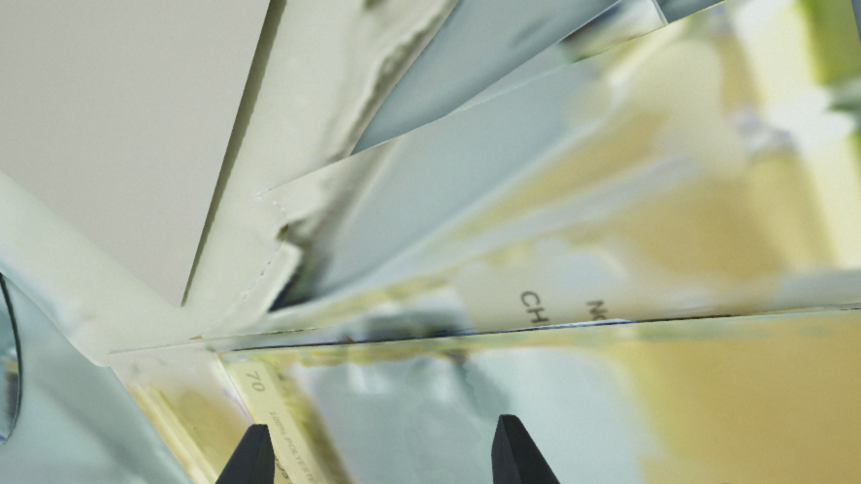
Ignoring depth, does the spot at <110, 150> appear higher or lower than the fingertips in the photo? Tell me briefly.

In the photo, the spot at <110, 150> appears higher than the fingertips.

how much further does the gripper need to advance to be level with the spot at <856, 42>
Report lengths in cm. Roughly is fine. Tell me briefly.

9 cm from the fingertips.

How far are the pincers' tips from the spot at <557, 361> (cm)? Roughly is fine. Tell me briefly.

Estimated at 14 cm.

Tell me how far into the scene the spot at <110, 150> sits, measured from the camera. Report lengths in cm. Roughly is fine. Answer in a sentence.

I'd estimate 30 cm.

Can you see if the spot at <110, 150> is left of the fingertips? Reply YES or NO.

YES

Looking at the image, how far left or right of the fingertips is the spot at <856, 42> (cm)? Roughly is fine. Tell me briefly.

Approximately 12 cm to the right.

